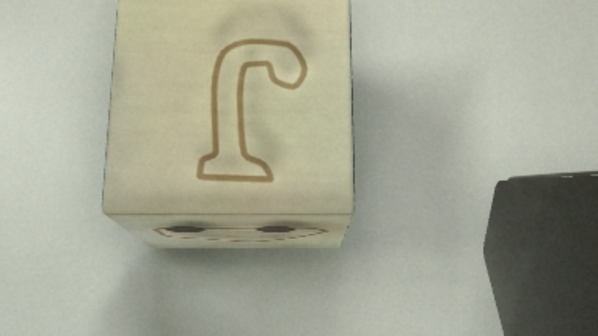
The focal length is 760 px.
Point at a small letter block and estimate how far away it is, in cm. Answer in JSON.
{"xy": [207, 85], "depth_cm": 9.0}
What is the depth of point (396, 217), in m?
0.116
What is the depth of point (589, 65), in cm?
12.4
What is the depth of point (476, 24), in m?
0.126
